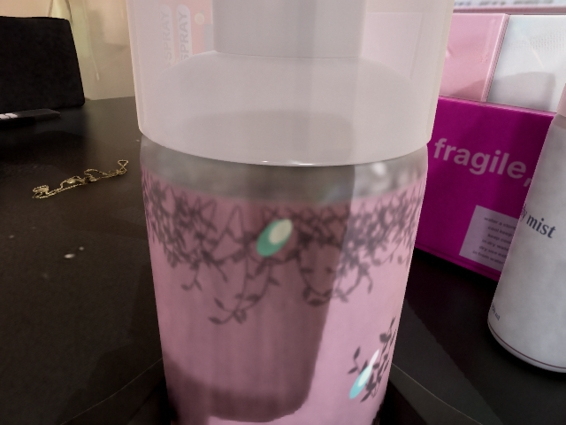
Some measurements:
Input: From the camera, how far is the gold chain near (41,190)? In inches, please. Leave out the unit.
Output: 14.6
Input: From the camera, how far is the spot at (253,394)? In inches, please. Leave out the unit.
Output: 2.6
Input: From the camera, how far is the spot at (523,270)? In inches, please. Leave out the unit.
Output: 7.7
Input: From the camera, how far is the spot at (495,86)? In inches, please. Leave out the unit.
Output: 10.0
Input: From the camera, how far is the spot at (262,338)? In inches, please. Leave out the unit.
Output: 2.4
